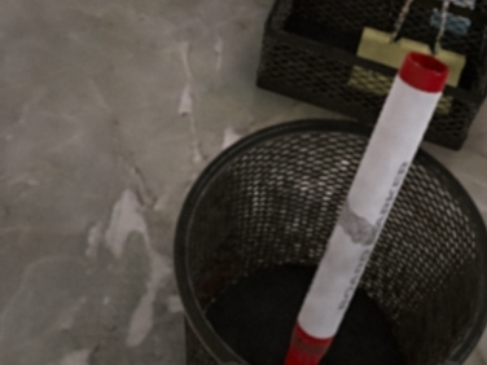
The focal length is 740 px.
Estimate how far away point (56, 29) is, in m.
0.353
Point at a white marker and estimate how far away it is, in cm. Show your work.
Position in the image: (345, 247)
Endpoints: (351, 187), (392, 204)
Span in the image = √((392 − 351)² + (204 − 187)²) = 44 px
Physical span ≈ 1.3 cm
Depth = focal length × physical span / span in the image = 740 × 1.3 / 44 = 21.9 cm
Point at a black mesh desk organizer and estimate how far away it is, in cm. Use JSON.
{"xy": [319, 26], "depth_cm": 37.8}
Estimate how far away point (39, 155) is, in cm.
31.5
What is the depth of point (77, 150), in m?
0.319
